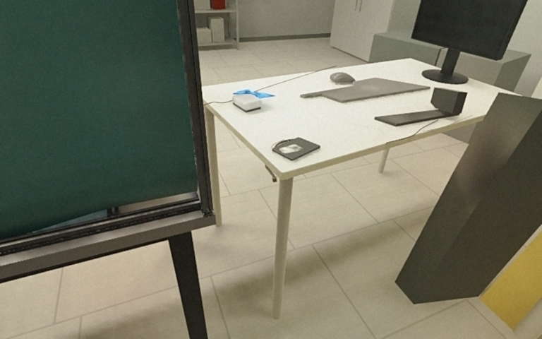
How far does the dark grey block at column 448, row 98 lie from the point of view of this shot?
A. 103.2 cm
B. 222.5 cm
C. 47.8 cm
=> A.
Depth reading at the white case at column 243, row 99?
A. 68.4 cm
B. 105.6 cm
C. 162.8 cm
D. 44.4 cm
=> B.
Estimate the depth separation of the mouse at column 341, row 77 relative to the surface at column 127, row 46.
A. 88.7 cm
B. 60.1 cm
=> A.
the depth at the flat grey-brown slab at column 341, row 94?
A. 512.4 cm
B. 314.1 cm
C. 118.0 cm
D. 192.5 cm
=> C.
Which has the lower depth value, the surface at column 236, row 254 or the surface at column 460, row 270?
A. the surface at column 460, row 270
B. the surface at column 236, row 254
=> A.
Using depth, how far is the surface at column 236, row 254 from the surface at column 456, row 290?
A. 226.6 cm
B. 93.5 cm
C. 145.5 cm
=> B.
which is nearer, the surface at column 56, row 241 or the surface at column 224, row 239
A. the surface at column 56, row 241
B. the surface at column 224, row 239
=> A.
